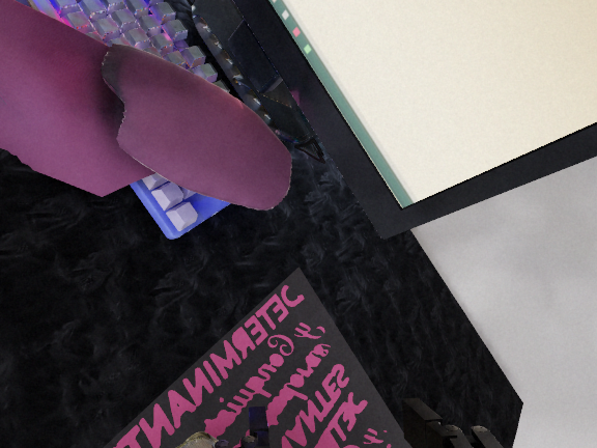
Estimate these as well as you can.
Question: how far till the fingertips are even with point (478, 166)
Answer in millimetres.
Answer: I'd say 103 mm.

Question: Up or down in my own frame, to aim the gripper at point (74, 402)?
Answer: Move down.

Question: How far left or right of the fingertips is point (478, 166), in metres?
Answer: Something like 0.129 m right.

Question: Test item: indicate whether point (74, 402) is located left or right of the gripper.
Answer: For point (74, 402), it's left.

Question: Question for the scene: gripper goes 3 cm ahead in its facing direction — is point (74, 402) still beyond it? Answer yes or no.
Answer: Yes

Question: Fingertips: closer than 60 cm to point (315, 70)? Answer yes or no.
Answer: Yes

